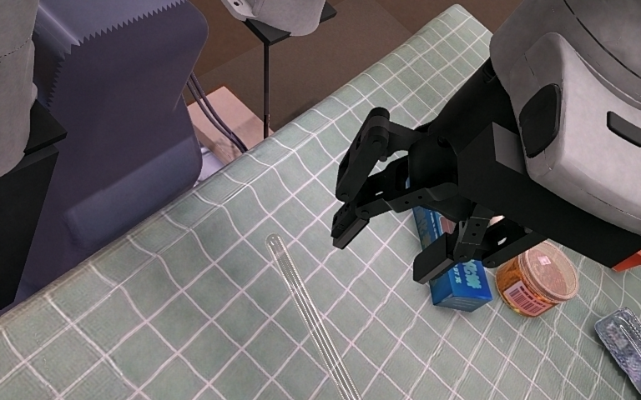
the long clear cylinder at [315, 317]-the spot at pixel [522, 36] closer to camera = The spot at pixel [522, 36].
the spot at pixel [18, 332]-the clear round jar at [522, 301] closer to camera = The spot at pixel [18, 332].
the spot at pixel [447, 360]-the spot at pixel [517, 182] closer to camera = The spot at pixel [517, 182].
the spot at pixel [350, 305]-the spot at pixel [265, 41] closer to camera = The spot at pixel [350, 305].
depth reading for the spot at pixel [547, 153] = 26.4 centimetres.
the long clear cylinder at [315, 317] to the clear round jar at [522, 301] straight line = 29.3 centimetres.
